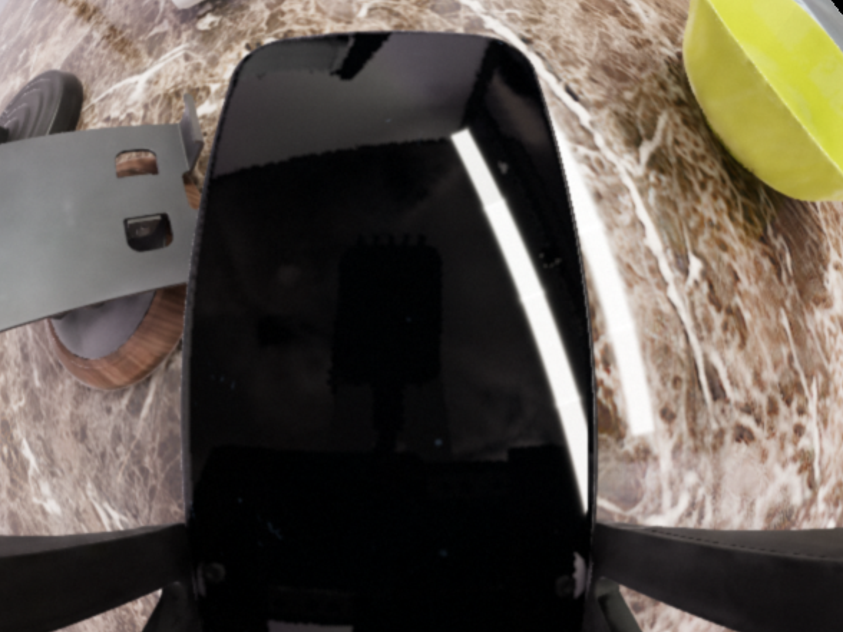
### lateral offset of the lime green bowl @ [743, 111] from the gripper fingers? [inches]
right: 4.5 inches

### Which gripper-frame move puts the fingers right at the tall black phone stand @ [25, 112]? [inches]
left: 8.2 inches, up: 6.7 inches, forward: 2.8 inches

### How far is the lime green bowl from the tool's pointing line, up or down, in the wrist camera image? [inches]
up: 4.7 inches

